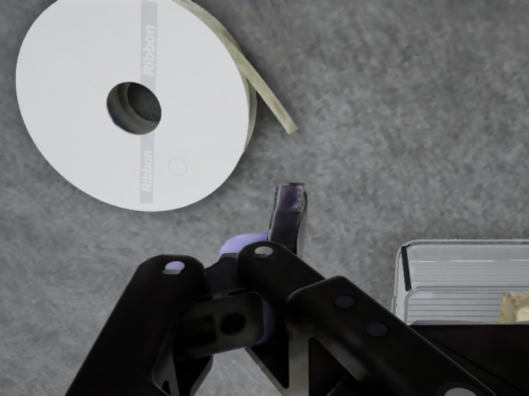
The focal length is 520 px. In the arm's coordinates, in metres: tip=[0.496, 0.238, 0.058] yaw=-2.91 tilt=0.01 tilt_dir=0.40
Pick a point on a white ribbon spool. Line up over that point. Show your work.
White ribbon spool: at (65, 94)
Where the gripper would land: (407, 151)
Error right in the image ≈ -0.125 m
Error up in the image ≈ 0.026 m
Image right, in the arm's axes = (cos(yaw), sin(yaw)) = (cos(-2.91), sin(-2.91)) = (-0.973, -0.230)
Image up, in the arm's axes = (-sin(yaw), cos(yaw)) = (0.230, -0.973)
Move = error right × image right + error up × image up = -0.125 × (-0.973, -0.230) + 0.026 × (0.230, -0.973) = (0.128, 0.003) m
New position = tip + move = (0.496, 0.238) + (0.128, 0.003) = (0.624, 0.241) m
Distance to move = √(0.128² + 0.003²) = 0.128 m
Lined up before the move (within 0.02 m)? 0.128 ≥ 0.02, so no
